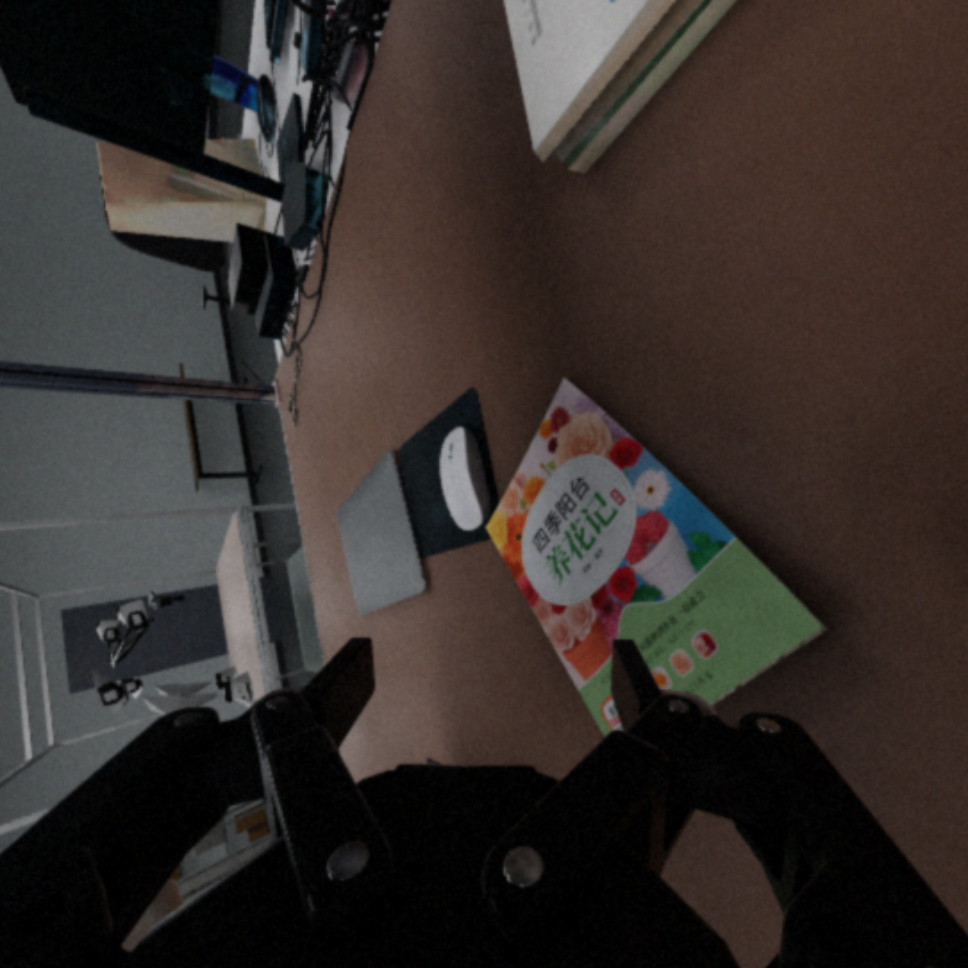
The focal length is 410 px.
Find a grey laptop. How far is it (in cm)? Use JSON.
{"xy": [384, 545], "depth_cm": 64.2}
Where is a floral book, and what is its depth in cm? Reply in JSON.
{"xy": [640, 581], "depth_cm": 28.6}
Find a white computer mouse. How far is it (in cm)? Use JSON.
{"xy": [468, 490], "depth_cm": 42.4}
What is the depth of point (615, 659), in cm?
14.0
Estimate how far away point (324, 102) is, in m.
0.67
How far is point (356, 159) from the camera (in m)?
0.60
